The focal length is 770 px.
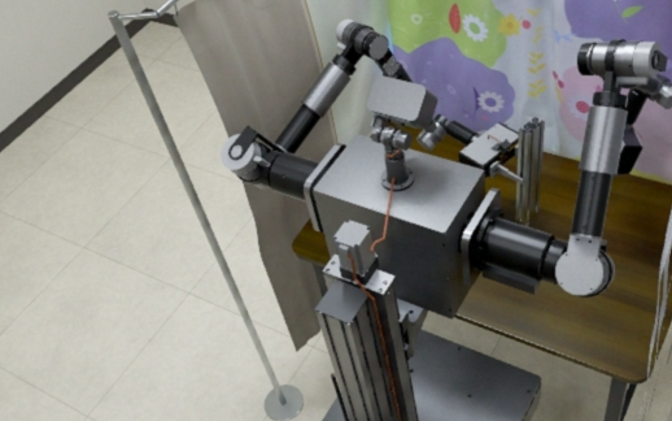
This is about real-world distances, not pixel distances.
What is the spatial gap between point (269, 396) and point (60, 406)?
791 millimetres

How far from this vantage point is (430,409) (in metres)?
2.167

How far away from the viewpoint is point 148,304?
3.108m

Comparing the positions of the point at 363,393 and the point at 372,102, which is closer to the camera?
the point at 372,102

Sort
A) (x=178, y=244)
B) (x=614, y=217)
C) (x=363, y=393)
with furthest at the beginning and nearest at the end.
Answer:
(x=178, y=244), (x=614, y=217), (x=363, y=393)

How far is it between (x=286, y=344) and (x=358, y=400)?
119.6 cm

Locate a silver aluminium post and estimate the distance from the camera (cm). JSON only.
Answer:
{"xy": [526, 195], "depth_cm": 190.1}

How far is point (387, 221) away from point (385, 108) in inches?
8.35

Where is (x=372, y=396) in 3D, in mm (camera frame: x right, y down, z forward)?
(80, 404, 1668)

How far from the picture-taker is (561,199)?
7.041 ft

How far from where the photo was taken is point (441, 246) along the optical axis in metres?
1.466

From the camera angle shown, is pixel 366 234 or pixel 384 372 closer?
pixel 366 234

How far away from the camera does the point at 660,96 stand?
1640 mm

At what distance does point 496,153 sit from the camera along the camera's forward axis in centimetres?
191.6

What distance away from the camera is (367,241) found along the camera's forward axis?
1443mm

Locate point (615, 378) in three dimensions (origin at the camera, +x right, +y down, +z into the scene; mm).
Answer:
(678, 407, 1849)

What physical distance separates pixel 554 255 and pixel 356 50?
0.710 m

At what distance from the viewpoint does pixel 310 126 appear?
6.003ft
